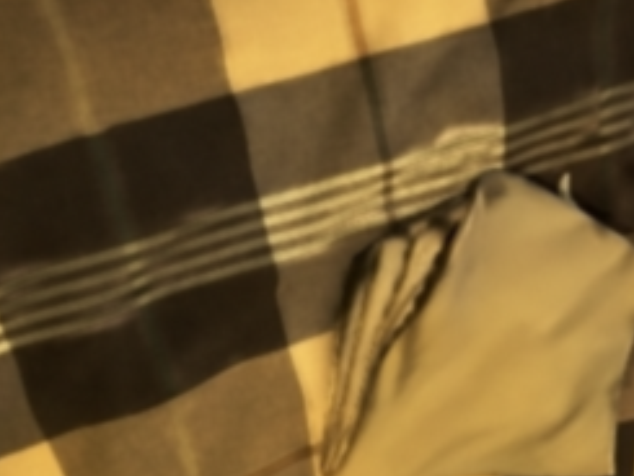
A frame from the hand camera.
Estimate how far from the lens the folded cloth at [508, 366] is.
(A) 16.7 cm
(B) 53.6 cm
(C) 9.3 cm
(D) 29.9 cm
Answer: B
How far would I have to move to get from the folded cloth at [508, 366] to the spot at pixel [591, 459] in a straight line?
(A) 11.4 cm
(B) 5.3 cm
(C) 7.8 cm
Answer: A
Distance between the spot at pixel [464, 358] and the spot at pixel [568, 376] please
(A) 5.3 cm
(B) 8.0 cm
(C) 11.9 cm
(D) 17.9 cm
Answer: B
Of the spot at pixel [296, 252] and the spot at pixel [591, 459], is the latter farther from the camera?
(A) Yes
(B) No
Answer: A
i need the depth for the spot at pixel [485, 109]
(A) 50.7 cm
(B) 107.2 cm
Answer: A
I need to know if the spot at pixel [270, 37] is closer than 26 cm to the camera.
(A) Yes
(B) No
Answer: B
